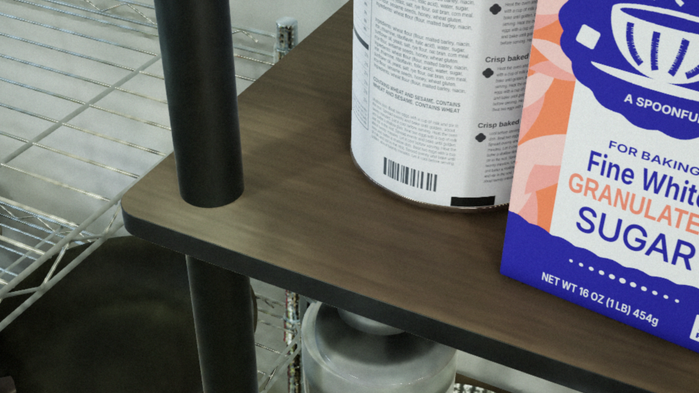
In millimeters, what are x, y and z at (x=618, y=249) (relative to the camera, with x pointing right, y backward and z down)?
(97, -334, 19)

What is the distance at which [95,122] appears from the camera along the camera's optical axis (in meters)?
1.014

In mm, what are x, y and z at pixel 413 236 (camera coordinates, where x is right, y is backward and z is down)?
(27, -393, 17)

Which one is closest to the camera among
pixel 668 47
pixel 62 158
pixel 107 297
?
pixel 668 47

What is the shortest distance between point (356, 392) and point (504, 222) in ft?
0.515

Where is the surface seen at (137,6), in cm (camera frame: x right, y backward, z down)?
(-20.6, -89.9, -18.4)

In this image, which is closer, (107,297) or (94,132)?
(94,132)

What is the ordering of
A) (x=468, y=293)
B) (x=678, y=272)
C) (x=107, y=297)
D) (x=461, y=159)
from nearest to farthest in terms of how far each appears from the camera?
(x=678, y=272), (x=468, y=293), (x=461, y=159), (x=107, y=297)

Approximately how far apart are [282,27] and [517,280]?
0.425 m

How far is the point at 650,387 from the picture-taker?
12.85 inches

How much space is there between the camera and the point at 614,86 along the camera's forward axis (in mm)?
302

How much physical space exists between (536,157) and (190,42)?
139mm

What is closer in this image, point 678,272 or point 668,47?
point 668,47

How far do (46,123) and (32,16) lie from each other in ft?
0.437

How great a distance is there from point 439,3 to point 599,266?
115 mm

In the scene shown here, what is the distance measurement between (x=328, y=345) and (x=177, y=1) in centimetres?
23.7

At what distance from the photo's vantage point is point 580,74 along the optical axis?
0.306 meters

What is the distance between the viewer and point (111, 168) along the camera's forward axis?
618 mm

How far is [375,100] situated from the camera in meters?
0.396

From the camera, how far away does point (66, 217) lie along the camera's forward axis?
44.44 inches

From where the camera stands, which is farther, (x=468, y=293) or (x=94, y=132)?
(x=94, y=132)

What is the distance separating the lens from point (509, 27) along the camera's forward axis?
35.4 centimetres

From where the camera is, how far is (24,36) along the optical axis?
996 mm
